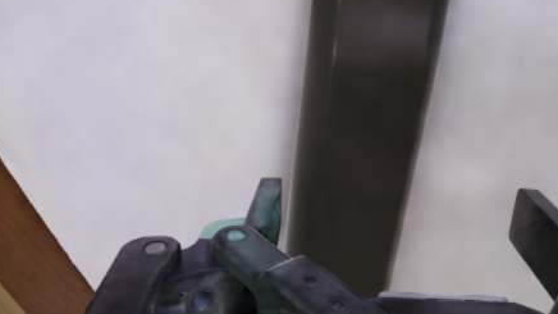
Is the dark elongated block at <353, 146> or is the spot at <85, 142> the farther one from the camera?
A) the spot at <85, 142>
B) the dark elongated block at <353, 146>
A
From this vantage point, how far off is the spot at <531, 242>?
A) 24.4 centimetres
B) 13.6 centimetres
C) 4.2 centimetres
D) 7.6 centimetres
B
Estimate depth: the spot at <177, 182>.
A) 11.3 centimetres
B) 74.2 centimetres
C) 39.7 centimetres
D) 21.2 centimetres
D
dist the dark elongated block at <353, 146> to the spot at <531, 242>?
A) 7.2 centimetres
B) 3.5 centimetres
A
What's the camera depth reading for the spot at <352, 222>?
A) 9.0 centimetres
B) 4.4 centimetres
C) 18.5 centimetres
C
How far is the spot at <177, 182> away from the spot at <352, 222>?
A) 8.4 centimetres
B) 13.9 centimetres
A
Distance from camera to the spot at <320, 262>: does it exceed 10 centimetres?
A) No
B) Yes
B
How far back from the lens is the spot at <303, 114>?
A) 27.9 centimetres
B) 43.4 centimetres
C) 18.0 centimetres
C
